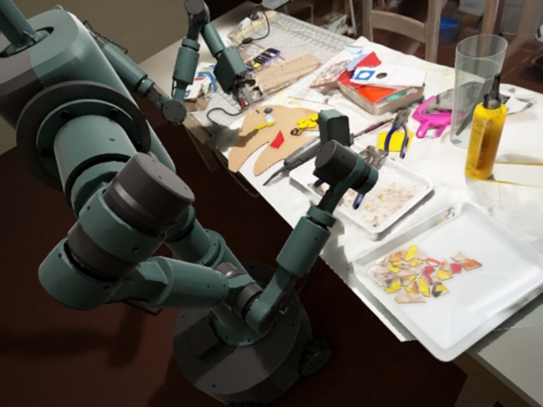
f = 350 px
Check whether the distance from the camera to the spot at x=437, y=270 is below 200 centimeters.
yes

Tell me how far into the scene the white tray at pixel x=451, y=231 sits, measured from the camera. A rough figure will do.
74 centimeters, roughly.

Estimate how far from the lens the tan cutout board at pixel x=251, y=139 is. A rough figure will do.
Somewhere near 114 centimeters.

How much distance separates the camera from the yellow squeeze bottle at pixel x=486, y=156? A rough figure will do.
75 centimeters or so.

